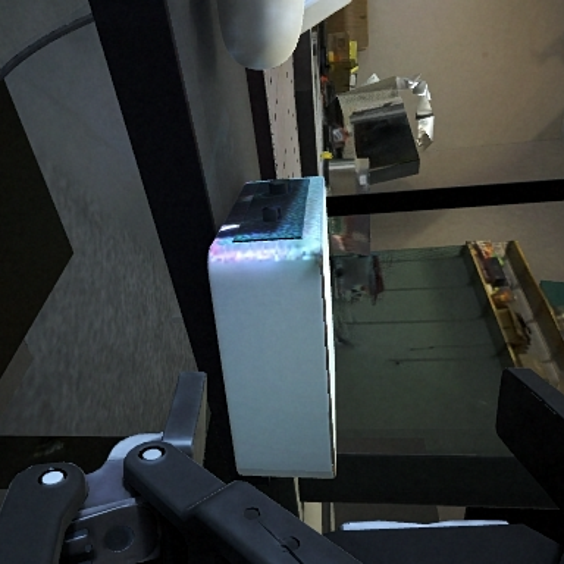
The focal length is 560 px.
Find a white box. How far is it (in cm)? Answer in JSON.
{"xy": [275, 411], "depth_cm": 23.0}
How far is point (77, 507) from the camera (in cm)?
10.2
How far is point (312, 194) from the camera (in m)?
0.26
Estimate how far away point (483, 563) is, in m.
0.09
